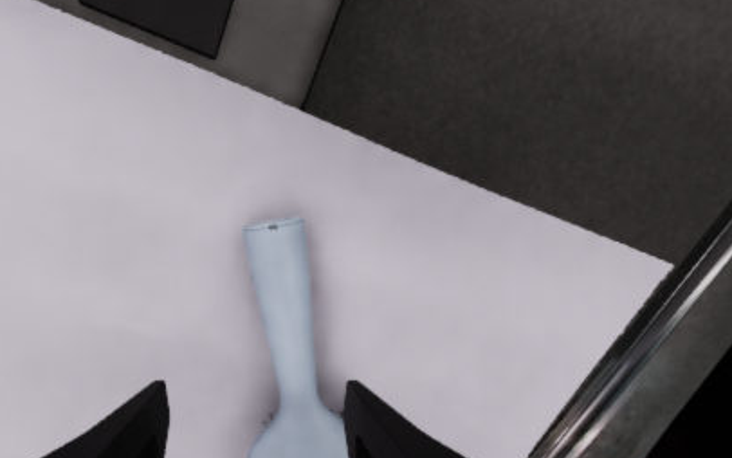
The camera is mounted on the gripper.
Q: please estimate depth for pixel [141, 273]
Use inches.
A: The depth is 7.6 inches.
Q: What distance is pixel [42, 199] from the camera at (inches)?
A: About 6.9 inches.
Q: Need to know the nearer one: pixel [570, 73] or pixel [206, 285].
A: Looks like pixel [206, 285].
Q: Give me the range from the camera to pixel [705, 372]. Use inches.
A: Estimated at 44.4 inches.
